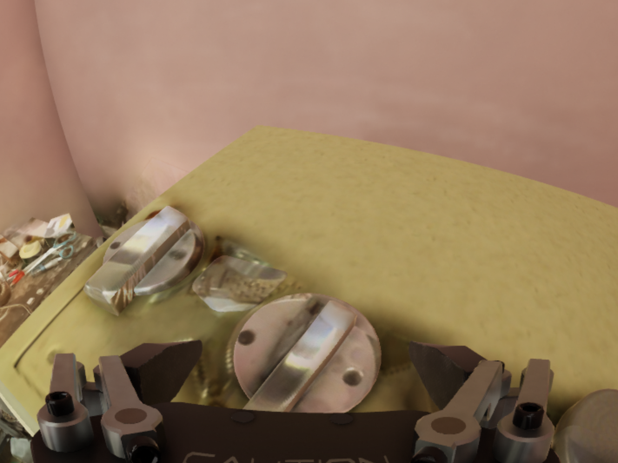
The distance between the camera and the tape roll near (24, 253) comes out to 31.5 inches.
The distance between the camera and the brown hollow cylinder near (2, 290) comes out to 26.6 inches.
The distance between the camera and the round metal disc near (302, 371) comes out to 5.7 inches.
The distance between the camera and the spot at pixel (344, 334) comes out to 6.6 inches.
The distance between the camera and the spot at pixel (614, 446) comes out to 3.5 inches.
The distance between the camera and the spot at pixel (588, 422) comes out to 4.0 inches.
The distance of the spot at pixel (249, 334) from the tape roll near (24, 253) is about 42.9 inches.
